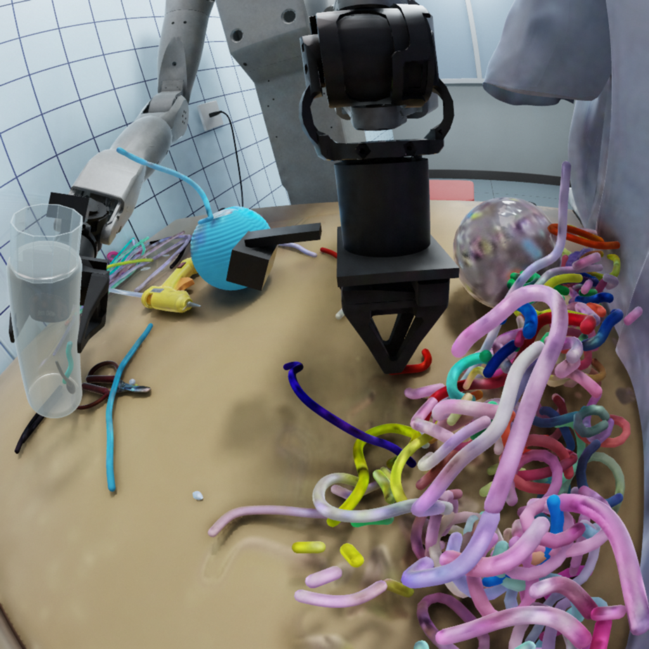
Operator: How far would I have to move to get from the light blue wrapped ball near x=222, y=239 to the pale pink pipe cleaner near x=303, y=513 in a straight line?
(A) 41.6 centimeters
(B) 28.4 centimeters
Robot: B
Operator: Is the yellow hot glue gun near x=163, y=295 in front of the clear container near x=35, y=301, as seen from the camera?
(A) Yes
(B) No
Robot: B
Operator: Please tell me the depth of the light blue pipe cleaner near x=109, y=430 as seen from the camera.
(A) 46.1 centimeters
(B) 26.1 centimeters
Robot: B
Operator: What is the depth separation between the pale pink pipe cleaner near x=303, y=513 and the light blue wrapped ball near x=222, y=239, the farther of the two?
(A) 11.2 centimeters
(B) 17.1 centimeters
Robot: B
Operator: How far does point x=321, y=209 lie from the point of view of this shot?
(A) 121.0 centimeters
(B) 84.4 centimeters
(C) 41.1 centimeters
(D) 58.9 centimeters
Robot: D
